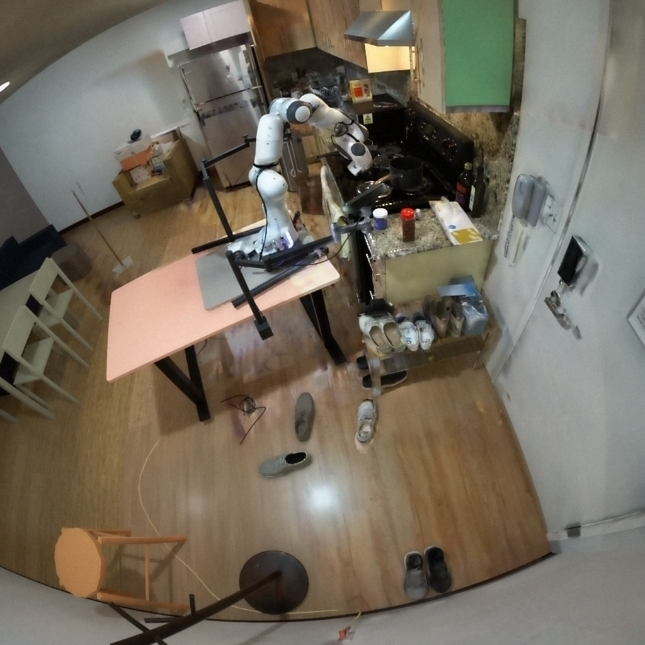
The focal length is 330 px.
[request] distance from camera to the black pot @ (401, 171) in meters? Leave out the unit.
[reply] 1.50
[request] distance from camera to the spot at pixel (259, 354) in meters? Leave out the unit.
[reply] 2.25
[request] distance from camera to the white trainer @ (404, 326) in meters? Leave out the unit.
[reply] 1.62
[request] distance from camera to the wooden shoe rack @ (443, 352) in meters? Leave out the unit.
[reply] 1.77
